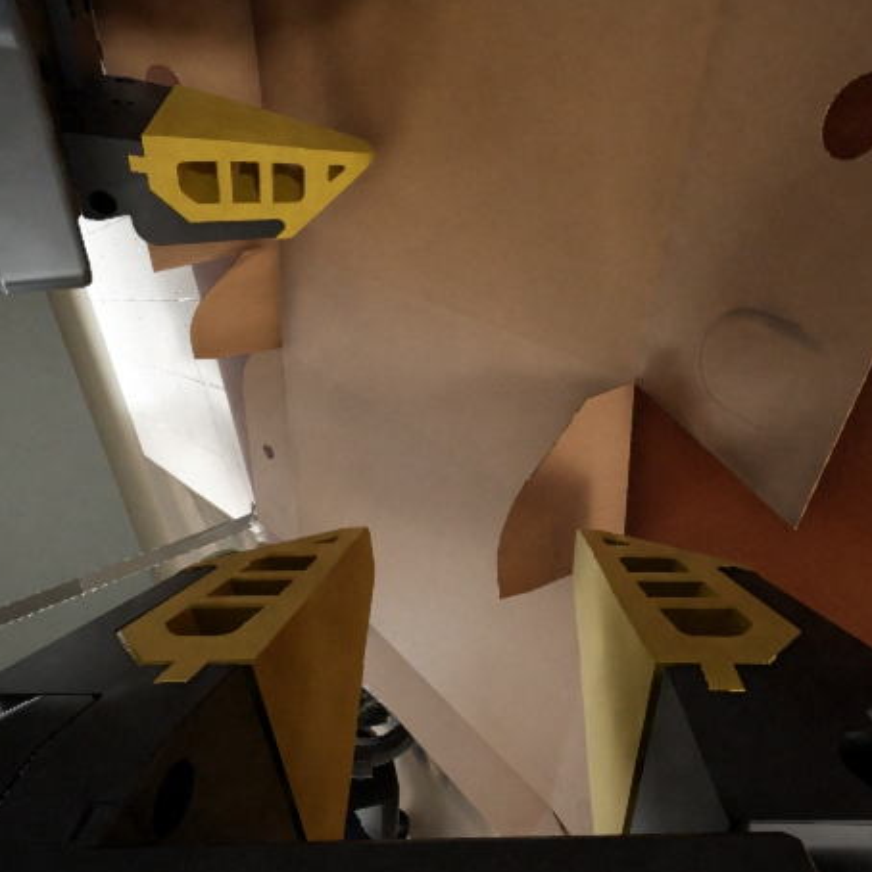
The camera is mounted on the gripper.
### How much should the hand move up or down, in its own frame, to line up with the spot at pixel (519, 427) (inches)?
Up by 0.4 inches

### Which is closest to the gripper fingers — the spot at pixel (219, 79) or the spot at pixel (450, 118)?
The spot at pixel (450, 118)

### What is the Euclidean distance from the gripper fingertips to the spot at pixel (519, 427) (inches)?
2.0 inches

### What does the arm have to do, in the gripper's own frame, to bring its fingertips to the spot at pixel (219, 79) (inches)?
Left by 3.7 inches, up by 4.3 inches, forward by 5.3 inches

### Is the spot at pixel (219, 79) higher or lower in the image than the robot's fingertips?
Higher

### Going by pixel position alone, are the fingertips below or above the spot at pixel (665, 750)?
Above

